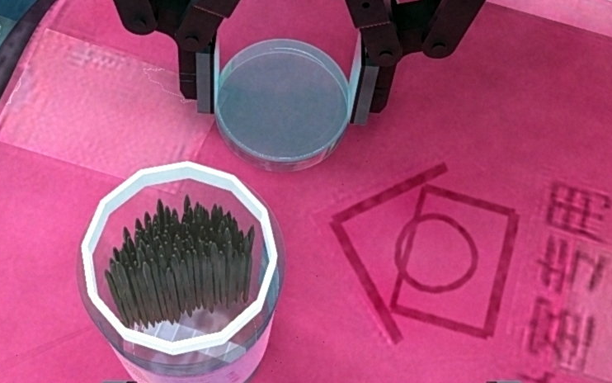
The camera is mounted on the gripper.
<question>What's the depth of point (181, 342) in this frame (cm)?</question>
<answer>21.2 centimeters</answer>
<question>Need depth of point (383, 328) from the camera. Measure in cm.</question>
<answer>33.1 centimeters</answer>
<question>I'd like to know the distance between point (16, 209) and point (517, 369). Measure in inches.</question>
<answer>7.8 inches</answer>
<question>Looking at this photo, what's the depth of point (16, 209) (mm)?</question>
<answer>335 millimeters</answer>
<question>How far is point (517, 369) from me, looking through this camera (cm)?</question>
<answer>32.9 centimeters</answer>
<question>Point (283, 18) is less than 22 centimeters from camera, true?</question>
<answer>nope</answer>
